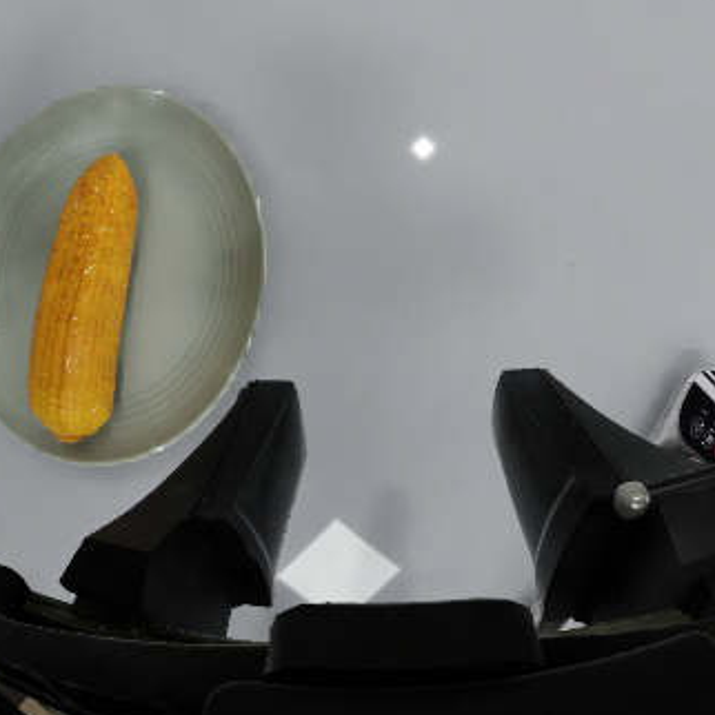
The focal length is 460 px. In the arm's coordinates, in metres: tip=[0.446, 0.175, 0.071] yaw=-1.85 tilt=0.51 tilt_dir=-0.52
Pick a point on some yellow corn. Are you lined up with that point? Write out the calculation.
Yellow corn: at (63, 378)
Spot straight below the gripper: (370, 385)
Offset right in the image ≈ -0.135 m
Offset up in the image ≈ 0.006 m
Image right, in the arm's axes = (cos(yaw), sin(yaw)) = (cos(-1.85), sin(-1.85)) = (-0.276, -0.961)
Image up, in the arm's axes = (-sin(yaw), cos(yaw)) = (0.961, -0.276)
Move = offset right * image right + offset up * image up = -0.135 * (-0.276, -0.961) + 0.006 * (0.961, -0.276) = (0.043, 0.128) m
Goal = tip + move = (0.446, 0.175) + (0.043, 0.128) = (0.489, 0.303) m
Length of the move = sqrt(0.043^2 + 0.128^2) = 0.135 m
Lined up (within 0.02 m)? 0.135 >= 0.02, so no
